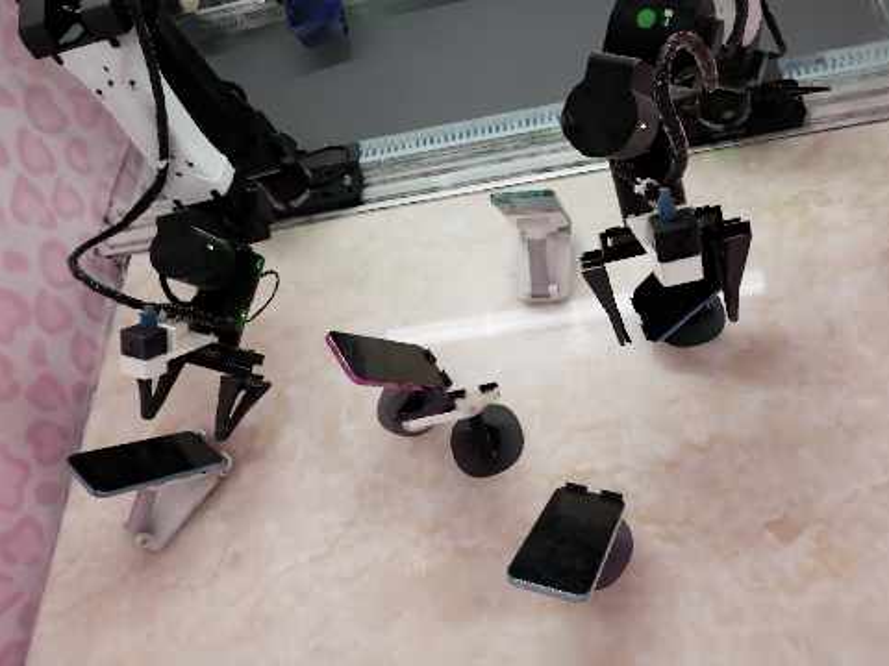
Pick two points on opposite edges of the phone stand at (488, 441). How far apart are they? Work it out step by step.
Physical span ≈ 8.2 cm
Endpoints: (455, 459), (520, 425)
Span in pixels = √((520 − 455)² + (459 − 425)²) = 73 px
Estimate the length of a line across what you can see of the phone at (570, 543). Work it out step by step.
Physical span ≈ 7.4 cm
Endpoints: (531, 528), (607, 558)
Span in pixels = √((607 − 531)² + (558 − 528)²) = 82 px
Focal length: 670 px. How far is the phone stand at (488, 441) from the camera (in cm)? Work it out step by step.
Depth = focal length × physical span / span in pixels = 670 × 8.2 / 73 = 75.3 cm
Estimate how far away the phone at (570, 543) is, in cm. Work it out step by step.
Depth = focal length × physical span / span in pixels = 670 × 7.4 / 82 = 60.5 cm
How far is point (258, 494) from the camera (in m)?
0.79
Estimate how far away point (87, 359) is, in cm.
98.0
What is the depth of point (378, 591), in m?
0.71
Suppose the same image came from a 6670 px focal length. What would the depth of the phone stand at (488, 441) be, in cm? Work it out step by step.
Depth = focal length × physical span / span in pixels = 6670 × 8.2 / 73 = 749.2 cm
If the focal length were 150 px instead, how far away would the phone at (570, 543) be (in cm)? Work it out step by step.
Depth = focal length × physical span / span in pixels = 150 × 7.4 / 82 = 13.5 cm
